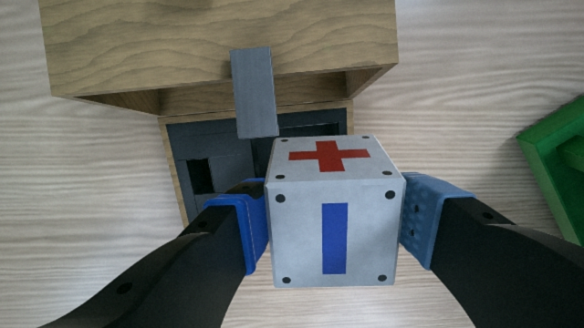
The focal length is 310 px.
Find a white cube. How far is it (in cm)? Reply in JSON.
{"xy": [328, 226], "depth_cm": 10.9}
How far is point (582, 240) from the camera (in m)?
0.217
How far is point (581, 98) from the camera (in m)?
0.197
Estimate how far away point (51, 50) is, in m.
0.097
